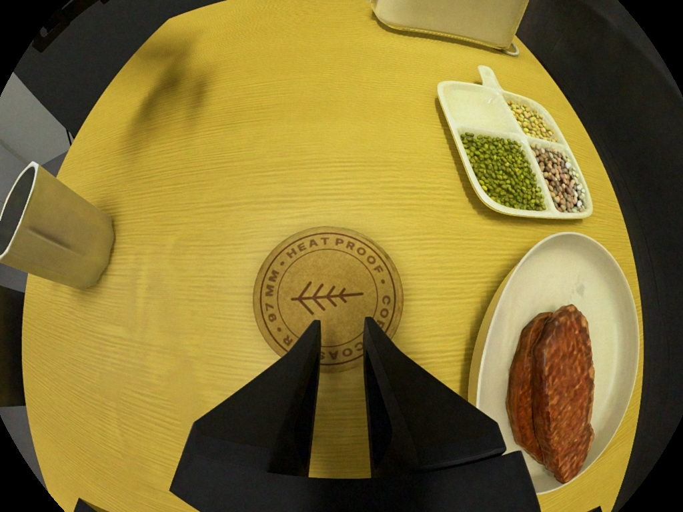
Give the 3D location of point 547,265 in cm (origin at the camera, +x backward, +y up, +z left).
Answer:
(-17.0, -0.8, -17.2)

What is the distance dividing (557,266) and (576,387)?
104 millimetres

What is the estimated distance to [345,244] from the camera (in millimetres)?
172

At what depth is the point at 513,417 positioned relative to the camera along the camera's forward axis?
12.9 cm

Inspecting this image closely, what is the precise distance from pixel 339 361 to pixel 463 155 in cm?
17.7

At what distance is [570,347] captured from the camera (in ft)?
0.402

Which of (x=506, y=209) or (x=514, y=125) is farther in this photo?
(x=514, y=125)

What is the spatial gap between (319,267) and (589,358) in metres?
0.215

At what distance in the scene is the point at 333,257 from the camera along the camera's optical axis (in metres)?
0.169

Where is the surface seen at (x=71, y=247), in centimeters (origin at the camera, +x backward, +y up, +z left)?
(-12.4, 0.7, 21.3)

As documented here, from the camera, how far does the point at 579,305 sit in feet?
0.527

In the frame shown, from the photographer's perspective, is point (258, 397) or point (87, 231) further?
point (87, 231)

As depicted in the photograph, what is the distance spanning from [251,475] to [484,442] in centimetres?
4.3

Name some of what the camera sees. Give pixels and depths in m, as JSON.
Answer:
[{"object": "white sectioned dish", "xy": [479, 111], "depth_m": 0.219}, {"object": "reddish-brown steak", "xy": [570, 357], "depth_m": 0.121}, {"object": "mug", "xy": [66, 251], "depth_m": 0.121}]

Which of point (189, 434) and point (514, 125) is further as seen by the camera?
point (514, 125)

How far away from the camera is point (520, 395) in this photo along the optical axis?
129 mm

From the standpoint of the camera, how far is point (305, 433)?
0.081m

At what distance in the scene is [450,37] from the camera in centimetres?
26.8
